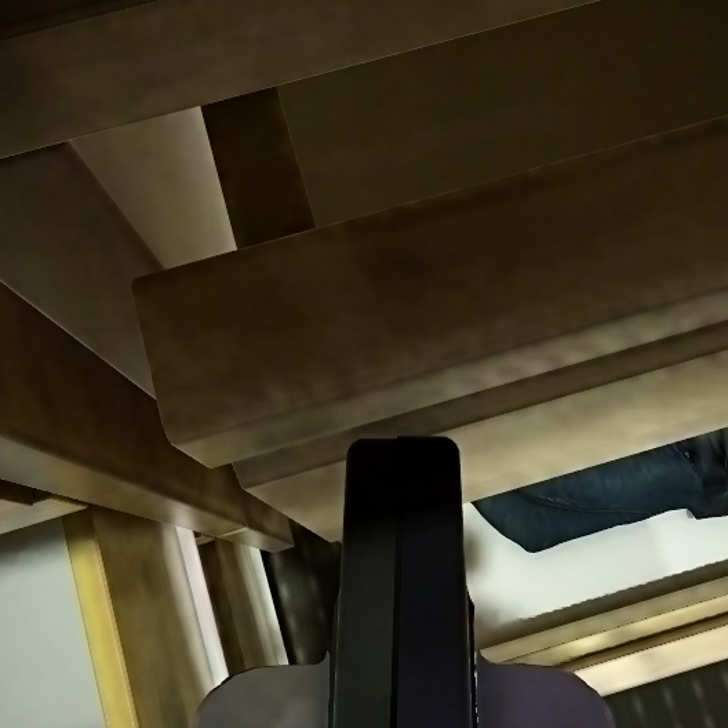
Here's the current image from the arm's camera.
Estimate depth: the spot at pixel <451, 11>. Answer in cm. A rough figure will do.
~10 cm

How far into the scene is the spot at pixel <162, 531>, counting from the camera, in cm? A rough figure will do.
~49 cm

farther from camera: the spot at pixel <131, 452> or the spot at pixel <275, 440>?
the spot at pixel <131, 452>

